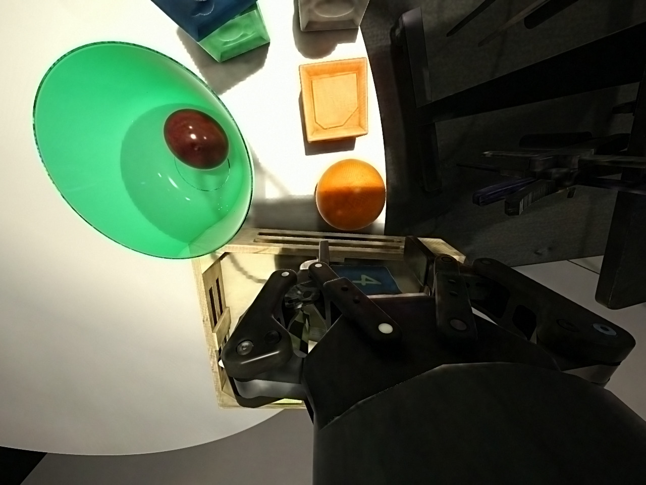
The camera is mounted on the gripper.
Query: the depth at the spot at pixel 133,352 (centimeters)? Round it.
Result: around 35 centimeters
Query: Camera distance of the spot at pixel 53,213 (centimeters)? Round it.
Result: around 26 centimeters
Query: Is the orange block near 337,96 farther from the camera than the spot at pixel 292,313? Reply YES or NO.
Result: YES
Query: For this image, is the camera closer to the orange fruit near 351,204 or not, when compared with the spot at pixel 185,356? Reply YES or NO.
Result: YES
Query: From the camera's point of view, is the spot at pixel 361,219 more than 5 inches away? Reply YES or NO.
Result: YES
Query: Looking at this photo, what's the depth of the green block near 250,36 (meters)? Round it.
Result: around 0.19 meters
